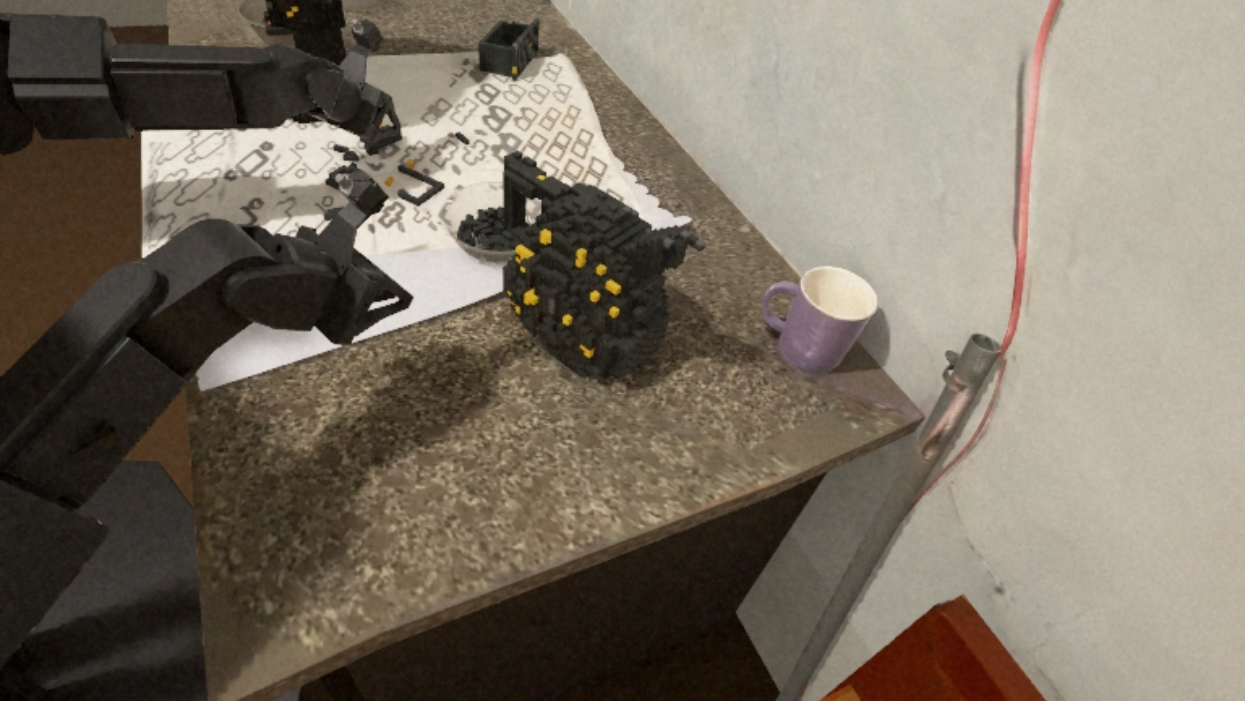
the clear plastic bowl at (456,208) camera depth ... 88 cm.
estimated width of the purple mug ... 11 cm.
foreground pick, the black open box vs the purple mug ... The purple mug.
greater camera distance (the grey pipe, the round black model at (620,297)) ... The grey pipe.
